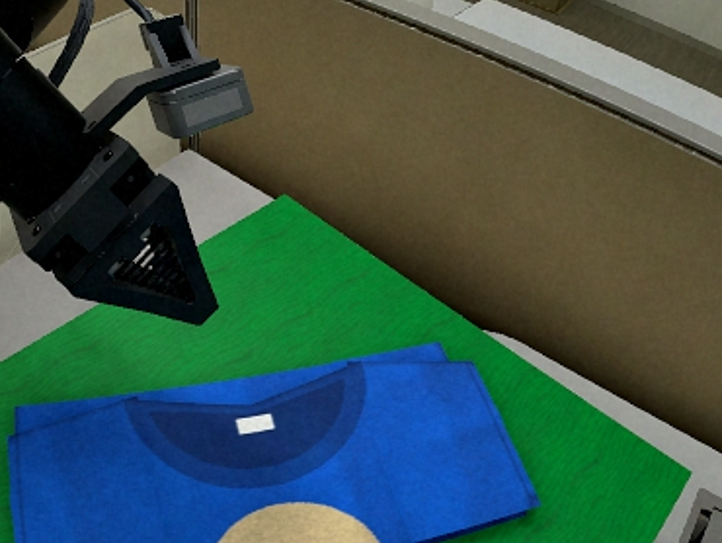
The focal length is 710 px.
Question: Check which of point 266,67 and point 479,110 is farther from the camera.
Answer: Point 266,67.

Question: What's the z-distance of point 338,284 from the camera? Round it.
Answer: Around 58 centimeters.

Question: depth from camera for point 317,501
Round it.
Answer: Around 43 centimeters.

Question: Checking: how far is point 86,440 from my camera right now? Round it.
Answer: Around 43 centimeters.

